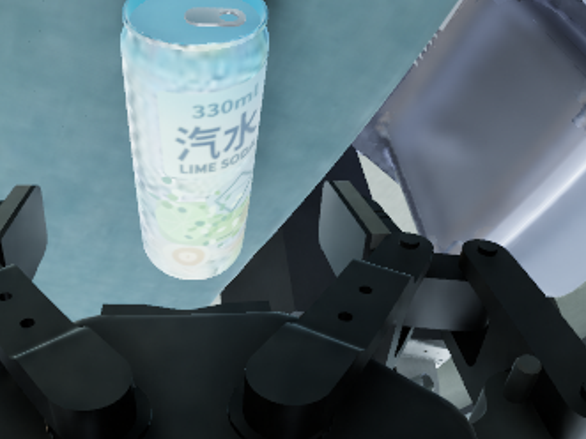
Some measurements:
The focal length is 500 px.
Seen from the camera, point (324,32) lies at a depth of 20.9cm.
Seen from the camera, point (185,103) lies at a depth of 16.0cm.
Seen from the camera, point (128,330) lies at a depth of 8.0cm.
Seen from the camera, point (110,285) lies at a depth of 35.1cm.
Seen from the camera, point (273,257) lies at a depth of 48.0cm.
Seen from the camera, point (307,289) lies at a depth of 44.8cm.
